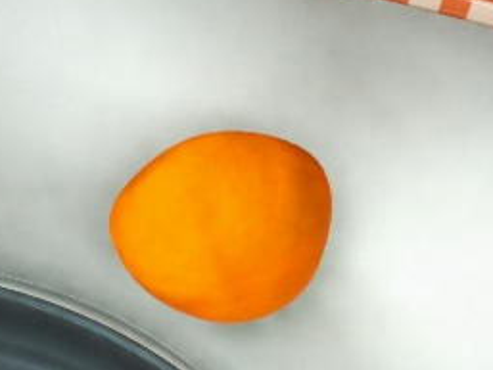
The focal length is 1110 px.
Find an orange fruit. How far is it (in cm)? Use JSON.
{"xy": [177, 240], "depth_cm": 27.1}
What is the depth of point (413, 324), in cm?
33.3
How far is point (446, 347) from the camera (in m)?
0.336
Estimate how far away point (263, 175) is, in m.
0.276
